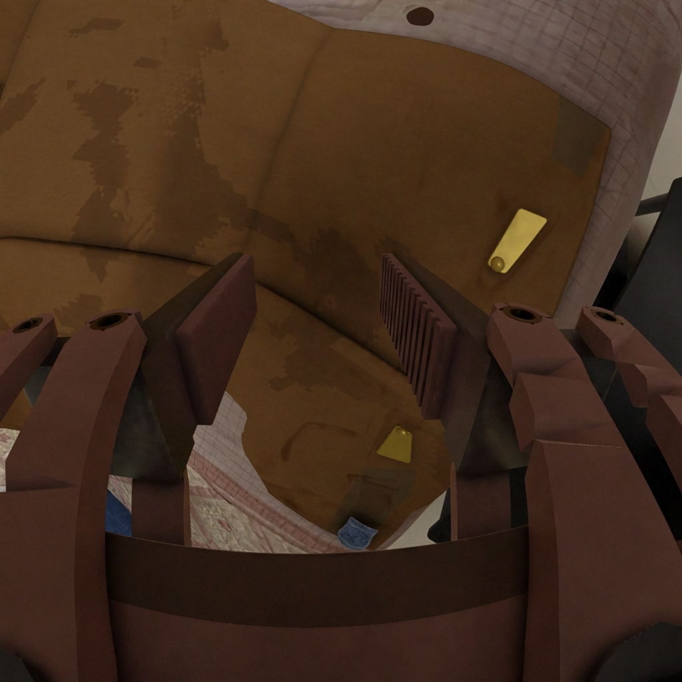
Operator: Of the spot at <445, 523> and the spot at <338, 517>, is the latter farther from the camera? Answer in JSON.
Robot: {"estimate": false}
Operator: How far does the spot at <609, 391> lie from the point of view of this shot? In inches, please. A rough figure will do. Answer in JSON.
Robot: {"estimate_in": 11}
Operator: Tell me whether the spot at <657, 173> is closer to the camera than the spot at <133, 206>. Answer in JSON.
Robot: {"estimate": false}
